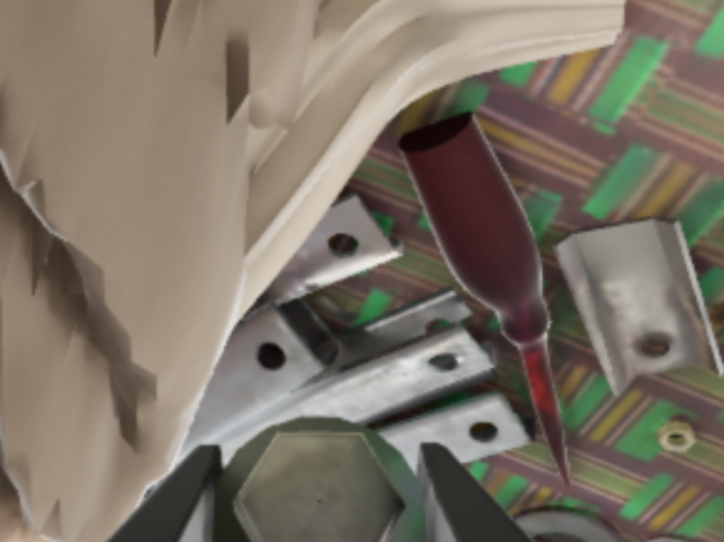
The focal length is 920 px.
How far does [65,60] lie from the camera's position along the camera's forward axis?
153 millimetres

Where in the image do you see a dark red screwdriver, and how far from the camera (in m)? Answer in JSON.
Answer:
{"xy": [506, 267], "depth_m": 0.289}

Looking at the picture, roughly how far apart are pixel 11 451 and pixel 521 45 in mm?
172

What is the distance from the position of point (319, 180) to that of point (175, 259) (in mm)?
65

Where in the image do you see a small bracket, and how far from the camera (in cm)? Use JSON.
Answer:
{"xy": [640, 289], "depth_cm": 31.1}

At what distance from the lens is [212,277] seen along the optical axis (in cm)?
17.8

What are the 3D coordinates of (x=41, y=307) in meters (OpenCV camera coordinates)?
(-0.054, 0.006, 0.151)

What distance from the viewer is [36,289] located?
0.151 metres

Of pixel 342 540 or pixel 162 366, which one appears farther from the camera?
pixel 162 366

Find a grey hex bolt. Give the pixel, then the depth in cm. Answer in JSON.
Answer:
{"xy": [339, 513], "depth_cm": 9.6}

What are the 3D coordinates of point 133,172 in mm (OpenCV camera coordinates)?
(-40, -17, 160)

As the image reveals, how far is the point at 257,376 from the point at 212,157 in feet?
0.506

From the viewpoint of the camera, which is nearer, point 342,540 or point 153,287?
point 342,540

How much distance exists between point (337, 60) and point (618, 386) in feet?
0.556

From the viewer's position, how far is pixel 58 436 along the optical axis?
148 millimetres

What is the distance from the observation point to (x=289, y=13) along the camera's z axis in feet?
0.674

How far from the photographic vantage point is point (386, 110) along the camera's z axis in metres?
0.241

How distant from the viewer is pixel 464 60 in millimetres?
251

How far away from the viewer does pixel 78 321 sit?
0.157m
